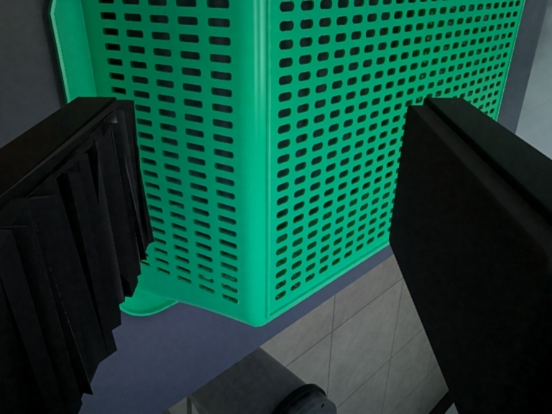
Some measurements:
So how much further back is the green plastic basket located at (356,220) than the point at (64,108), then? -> 213 mm
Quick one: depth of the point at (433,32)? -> 274 mm
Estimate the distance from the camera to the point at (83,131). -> 61 mm
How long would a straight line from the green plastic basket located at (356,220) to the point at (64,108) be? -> 229 mm
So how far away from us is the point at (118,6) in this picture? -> 214 mm
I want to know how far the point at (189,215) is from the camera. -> 243 mm
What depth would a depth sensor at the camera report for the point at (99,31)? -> 228 mm
